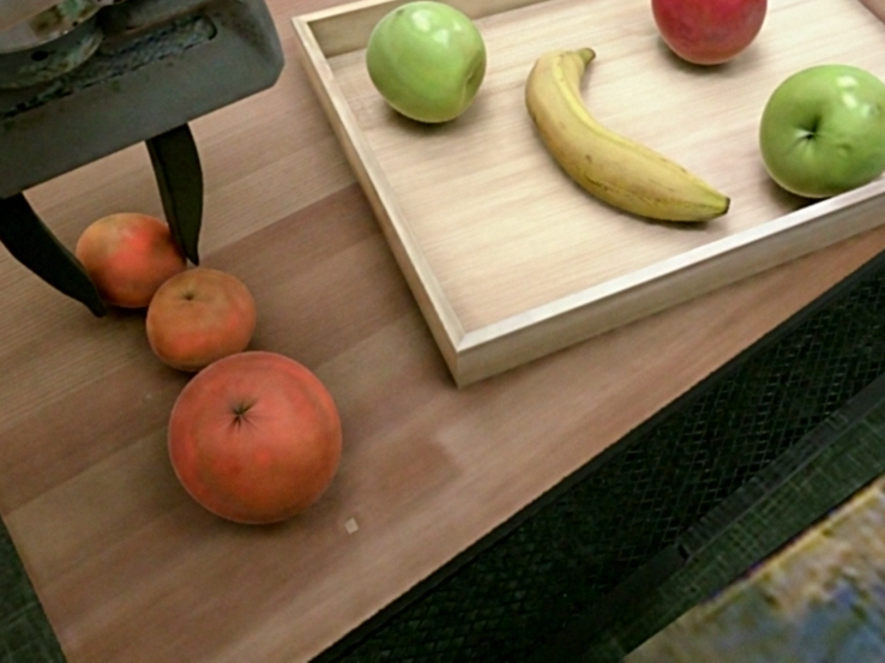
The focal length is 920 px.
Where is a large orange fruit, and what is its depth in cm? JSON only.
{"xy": [223, 452], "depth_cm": 38.8}
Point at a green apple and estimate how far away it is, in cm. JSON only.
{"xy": [835, 125], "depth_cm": 51.7}
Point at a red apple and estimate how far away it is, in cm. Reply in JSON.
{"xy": [706, 6], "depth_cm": 59.5}
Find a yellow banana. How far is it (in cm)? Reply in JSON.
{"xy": [655, 175], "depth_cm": 53.5}
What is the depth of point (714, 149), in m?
0.597
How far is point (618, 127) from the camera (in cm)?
60.6
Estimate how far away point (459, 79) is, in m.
0.559
